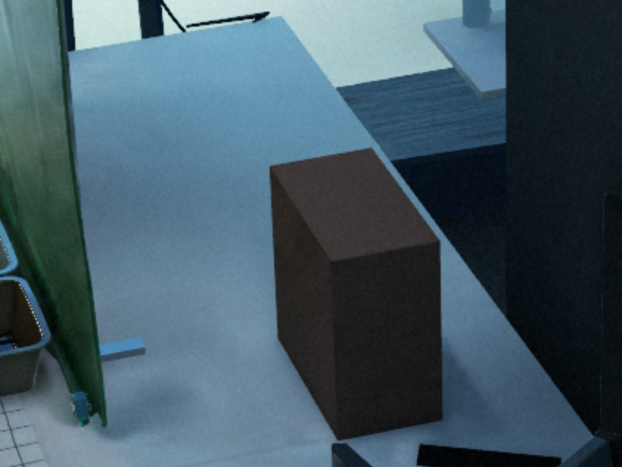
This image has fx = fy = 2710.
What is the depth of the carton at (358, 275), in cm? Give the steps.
Actual size: about 42.5 cm
Endpoints: (352, 151), (366, 435)
Apparent size = sqrt((366 - 352)^2 + (435 - 151)^2) = 284 px
Depth = focal length * actual size / apparent size = 2710 * 42.5 / 284 = 405.5 cm
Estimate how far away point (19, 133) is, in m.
4.237
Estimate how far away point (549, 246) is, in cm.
400.7
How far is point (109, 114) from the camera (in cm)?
486.2
